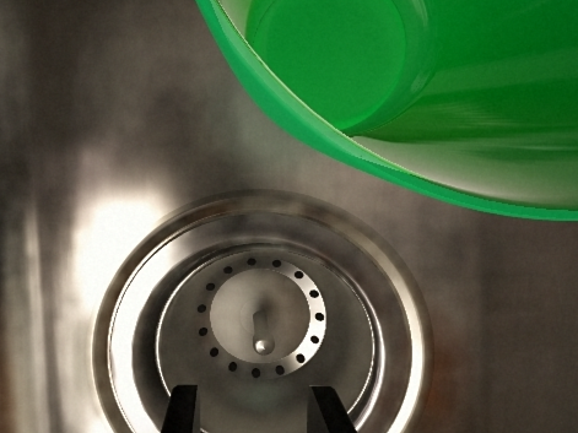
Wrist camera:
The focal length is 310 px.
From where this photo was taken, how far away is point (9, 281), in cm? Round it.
9 centimetres.

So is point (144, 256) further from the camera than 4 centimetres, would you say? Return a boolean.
True

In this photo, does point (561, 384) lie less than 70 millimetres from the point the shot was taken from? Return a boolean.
False

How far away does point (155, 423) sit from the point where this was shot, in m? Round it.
0.11 metres.

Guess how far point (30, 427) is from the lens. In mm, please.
100 millimetres.

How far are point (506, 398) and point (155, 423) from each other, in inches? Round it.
5 inches.

